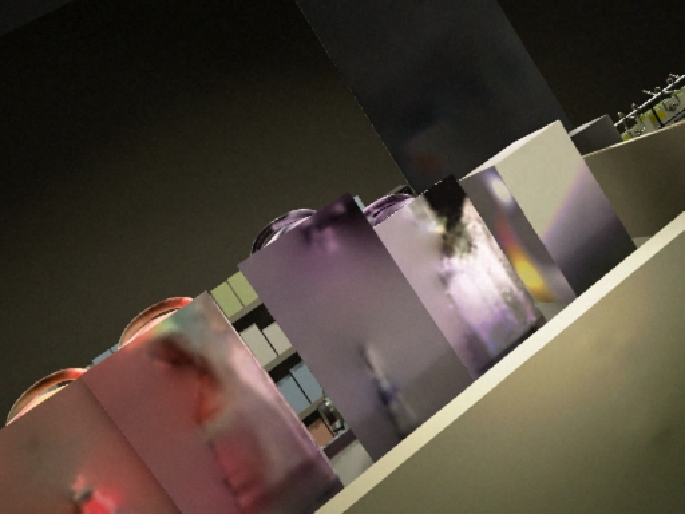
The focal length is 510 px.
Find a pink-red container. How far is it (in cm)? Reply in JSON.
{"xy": [229, 431], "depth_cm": 37.2}
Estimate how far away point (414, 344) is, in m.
0.399
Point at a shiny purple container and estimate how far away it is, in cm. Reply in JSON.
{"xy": [472, 263], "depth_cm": 41.3}
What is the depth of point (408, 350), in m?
0.398
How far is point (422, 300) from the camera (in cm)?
40.3
